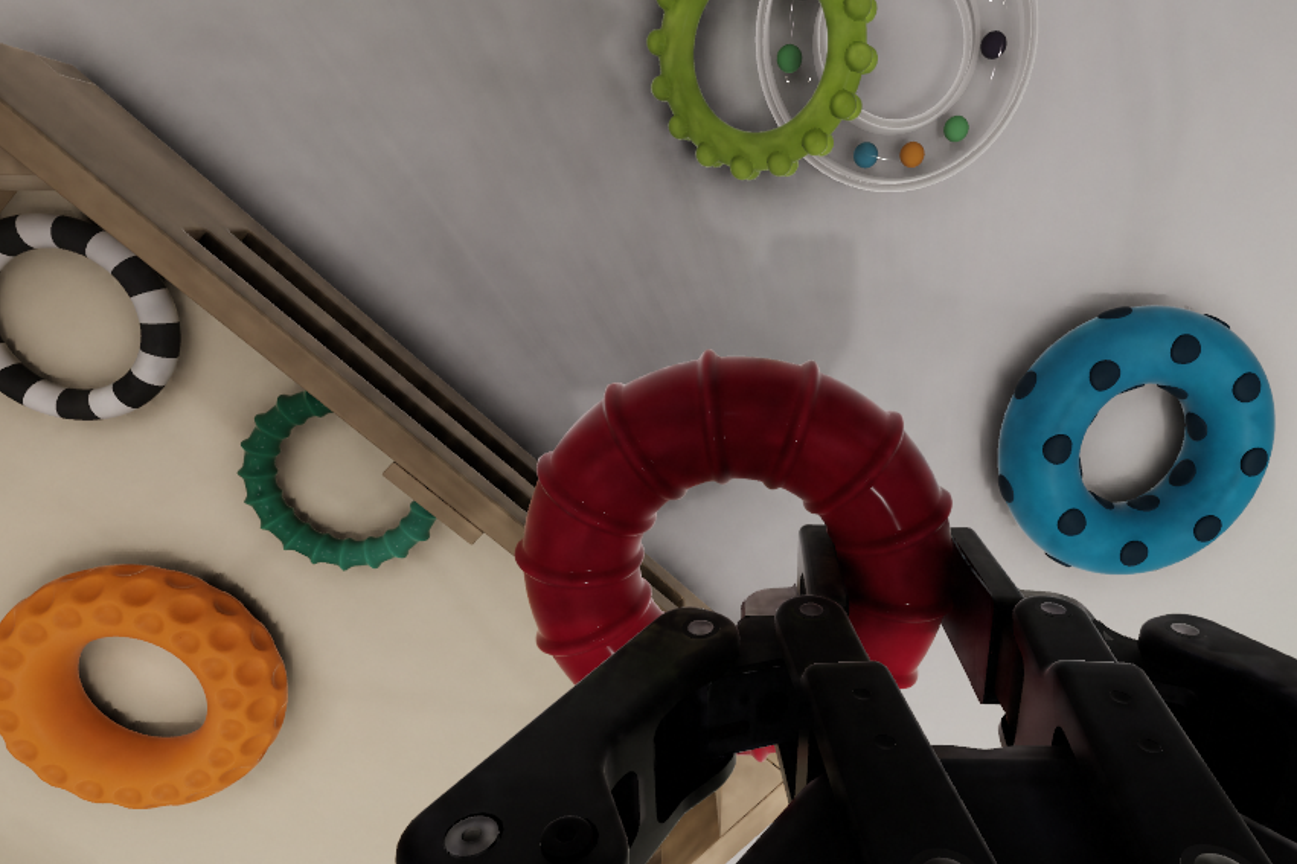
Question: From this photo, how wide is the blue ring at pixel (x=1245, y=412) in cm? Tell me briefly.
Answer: 9.4 cm or so.

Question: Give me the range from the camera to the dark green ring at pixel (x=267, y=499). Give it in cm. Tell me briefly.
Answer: Approximately 23.6 cm.

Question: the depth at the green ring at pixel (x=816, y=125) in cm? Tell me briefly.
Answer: Around 20.3 cm.

